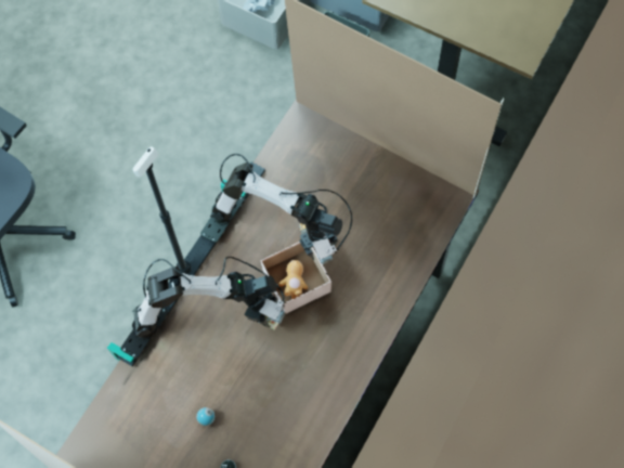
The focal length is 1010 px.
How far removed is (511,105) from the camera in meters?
4.68

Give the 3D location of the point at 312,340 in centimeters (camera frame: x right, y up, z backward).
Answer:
(0.2, -37.0, -348.9)

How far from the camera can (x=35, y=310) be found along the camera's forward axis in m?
4.35

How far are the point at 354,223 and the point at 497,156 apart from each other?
47.14 inches

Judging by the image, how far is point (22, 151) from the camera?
4647 mm

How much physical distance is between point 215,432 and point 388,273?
818 mm

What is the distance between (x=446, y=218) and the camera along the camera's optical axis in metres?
3.65

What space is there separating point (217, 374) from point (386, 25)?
7.103 ft

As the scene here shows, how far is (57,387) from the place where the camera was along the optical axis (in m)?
4.21

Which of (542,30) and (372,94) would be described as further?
(542,30)

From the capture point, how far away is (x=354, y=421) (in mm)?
4124

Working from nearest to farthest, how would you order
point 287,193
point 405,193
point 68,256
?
point 287,193 < point 405,193 < point 68,256

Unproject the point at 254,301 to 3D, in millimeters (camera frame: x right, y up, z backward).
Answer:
(-191, -223, -3326)

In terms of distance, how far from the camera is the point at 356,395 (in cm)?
341.0

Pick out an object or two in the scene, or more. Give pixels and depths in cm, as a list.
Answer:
- yellow animal toy (291,286): 349.0 cm

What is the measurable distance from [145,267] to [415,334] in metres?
1.21

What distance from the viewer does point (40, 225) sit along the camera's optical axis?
4500 millimetres

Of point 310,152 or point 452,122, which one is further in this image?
point 310,152
